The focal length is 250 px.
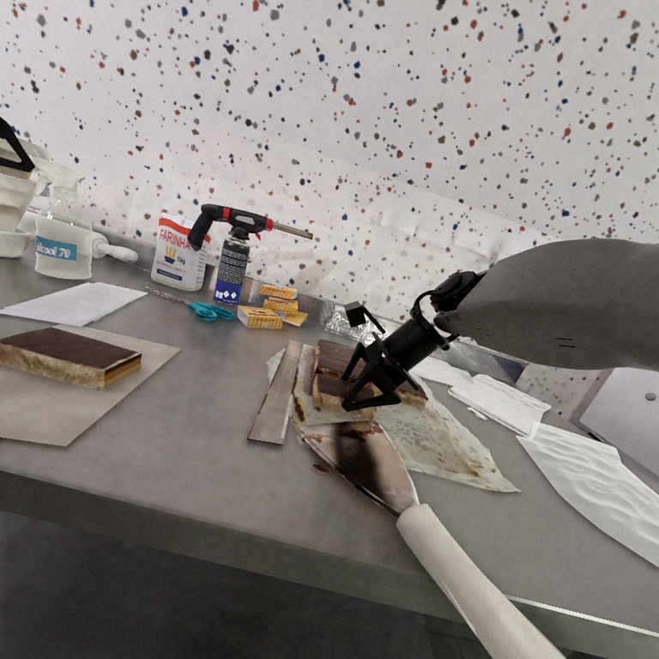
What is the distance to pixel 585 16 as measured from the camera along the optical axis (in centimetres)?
62.9

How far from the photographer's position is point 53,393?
0.242 meters

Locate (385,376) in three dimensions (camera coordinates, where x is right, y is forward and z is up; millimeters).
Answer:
(72, 322, -60)

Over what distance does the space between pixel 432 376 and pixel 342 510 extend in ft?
1.586

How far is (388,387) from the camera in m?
0.326

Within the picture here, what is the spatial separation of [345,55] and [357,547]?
1000mm

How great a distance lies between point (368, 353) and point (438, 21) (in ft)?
2.912

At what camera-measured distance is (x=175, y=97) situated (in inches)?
26.80

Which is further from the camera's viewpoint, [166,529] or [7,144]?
[7,144]

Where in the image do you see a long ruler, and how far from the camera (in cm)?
(278,400), 34.1 cm

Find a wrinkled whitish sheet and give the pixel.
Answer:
(595, 465)

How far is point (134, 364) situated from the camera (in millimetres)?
301

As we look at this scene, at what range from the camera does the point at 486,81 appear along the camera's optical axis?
667 mm

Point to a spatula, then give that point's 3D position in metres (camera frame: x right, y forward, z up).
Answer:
(376, 466), at (0.051, 0.273, -0.149)

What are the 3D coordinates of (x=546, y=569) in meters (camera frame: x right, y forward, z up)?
(0.199, 0.229, -0.220)

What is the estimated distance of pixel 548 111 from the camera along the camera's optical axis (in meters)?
0.684

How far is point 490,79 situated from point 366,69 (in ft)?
1.084

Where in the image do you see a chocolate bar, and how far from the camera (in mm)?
(331, 387), 374 mm

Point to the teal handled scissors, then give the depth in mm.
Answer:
[202,309], 560 mm

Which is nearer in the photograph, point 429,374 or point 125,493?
point 125,493

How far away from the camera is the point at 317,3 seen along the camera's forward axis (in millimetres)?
626
